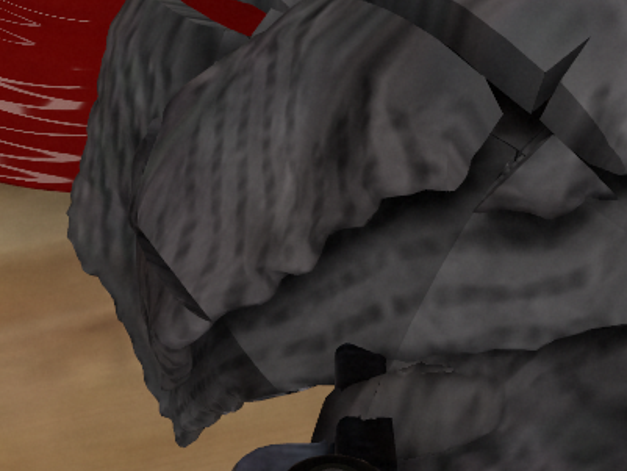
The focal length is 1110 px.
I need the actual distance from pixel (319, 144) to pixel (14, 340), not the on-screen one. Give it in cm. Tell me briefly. Straight-line distance, pixel (319, 144) to pixel (14, 340): 27.2 centimetres.
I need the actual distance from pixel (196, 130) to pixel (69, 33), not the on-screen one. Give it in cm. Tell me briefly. Straight-line distance, pixel (196, 130) to pixel (69, 33): 20.1 centimetres.
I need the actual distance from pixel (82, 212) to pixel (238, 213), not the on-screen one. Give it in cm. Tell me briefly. Straight-line distance, pixel (82, 212) to pixel (238, 213): 8.0 centimetres.
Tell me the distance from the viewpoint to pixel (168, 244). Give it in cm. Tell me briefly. Along the camera's viewing axis, pixel (168, 244) is 17.8 centimetres out.
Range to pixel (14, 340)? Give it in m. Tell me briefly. From where the picture was taken, pixel (14, 340) is about 0.407 metres away.
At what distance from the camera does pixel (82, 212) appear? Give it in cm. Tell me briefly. The distance from the camera to pixel (82, 212) is 23.9 centimetres.
